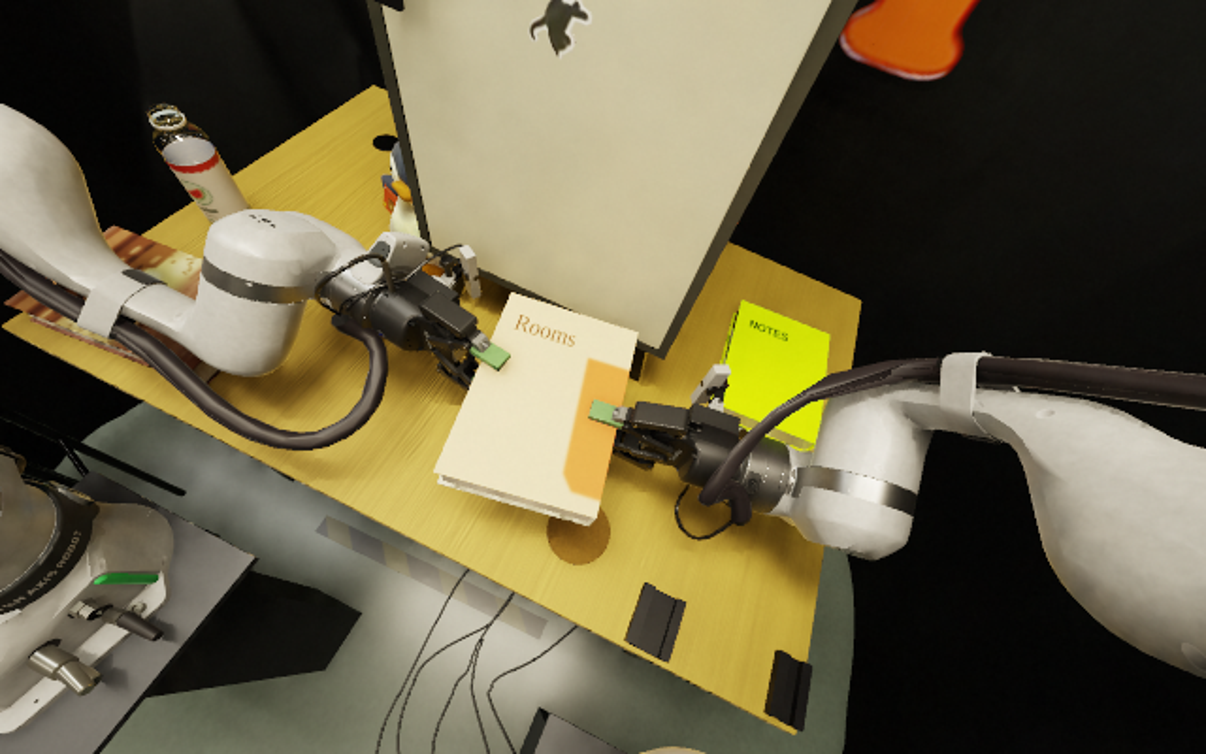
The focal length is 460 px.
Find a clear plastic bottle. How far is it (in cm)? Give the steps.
Pixel: (202, 163)
Opposite edges: (175, 174), (214, 148)
Size in the image = √((214 − 175)² + (174 − 148)²) = 47 px
True size ≈ 6.7 cm
Distance from the camera = focal length × true size / size in the image = 460 × 6.7 / 47 = 65.6 cm
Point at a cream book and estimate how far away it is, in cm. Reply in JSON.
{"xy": [539, 466], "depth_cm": 46.9}
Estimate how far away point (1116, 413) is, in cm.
27.5
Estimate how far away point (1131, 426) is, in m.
0.261
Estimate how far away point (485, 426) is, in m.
0.477
